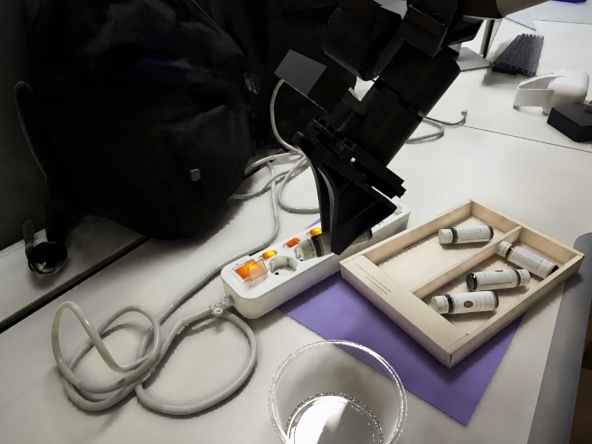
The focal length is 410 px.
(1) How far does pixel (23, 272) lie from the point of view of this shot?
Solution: 59.6cm
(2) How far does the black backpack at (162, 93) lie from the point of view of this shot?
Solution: 58.4cm
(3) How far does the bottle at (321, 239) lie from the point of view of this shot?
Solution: 42.3cm
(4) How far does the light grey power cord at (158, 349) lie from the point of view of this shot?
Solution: 44.8cm
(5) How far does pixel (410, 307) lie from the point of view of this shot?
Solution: 48.7cm
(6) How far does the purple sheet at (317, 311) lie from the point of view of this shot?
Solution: 52.3cm
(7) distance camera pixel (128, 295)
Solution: 55.4cm
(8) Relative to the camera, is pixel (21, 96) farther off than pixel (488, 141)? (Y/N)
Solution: N
